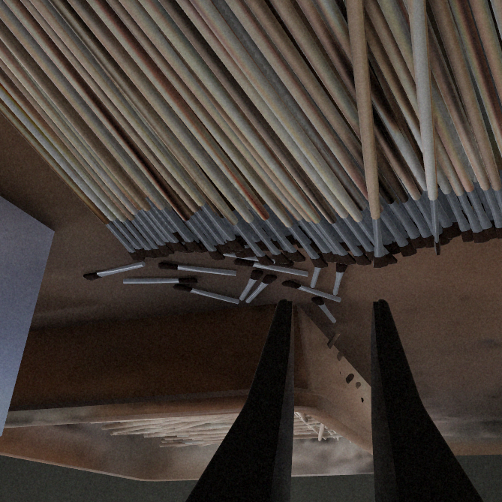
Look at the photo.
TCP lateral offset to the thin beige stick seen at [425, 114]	right 3 centimetres
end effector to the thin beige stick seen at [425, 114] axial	8 centimetres
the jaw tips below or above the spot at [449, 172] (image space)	below
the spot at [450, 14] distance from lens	17 centimetres
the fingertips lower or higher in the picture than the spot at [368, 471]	higher
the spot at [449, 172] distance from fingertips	10 centimetres
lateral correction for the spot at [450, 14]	right
